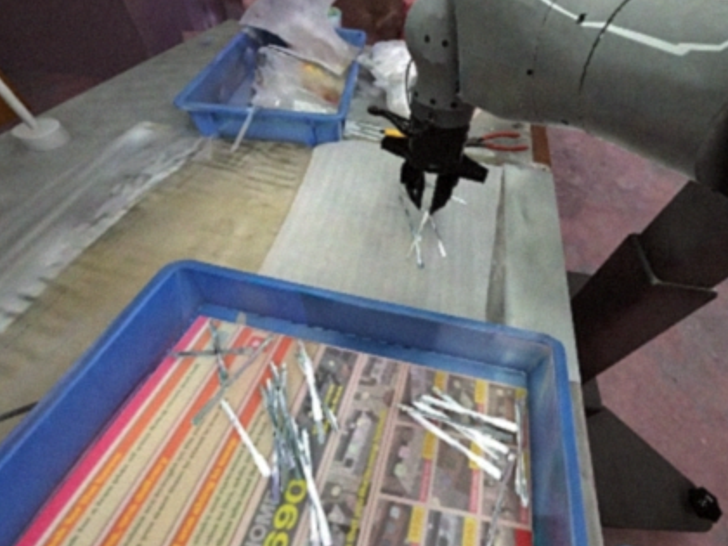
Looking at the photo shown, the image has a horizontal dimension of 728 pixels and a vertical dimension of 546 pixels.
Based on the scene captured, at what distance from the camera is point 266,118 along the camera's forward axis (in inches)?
23.52

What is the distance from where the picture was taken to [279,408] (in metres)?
0.388

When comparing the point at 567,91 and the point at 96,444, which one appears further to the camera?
the point at 96,444

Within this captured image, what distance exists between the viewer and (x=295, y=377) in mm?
403

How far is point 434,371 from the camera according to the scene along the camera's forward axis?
391 millimetres

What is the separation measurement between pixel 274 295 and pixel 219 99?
1.725 ft

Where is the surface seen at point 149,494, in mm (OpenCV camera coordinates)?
(-164, 174, 359)

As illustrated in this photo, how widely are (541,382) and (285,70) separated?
723 mm

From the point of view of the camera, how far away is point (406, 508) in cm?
33.4

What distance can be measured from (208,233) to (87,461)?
271mm

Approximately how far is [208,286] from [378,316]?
19.9 cm

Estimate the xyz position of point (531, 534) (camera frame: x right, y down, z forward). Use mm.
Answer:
(160, 228, 310)

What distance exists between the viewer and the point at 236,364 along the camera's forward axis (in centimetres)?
41.3

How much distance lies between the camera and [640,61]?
0.104 m

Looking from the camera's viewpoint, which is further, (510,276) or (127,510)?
(510,276)

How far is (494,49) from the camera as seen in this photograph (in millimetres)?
179

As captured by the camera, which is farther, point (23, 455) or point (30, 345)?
point (30, 345)
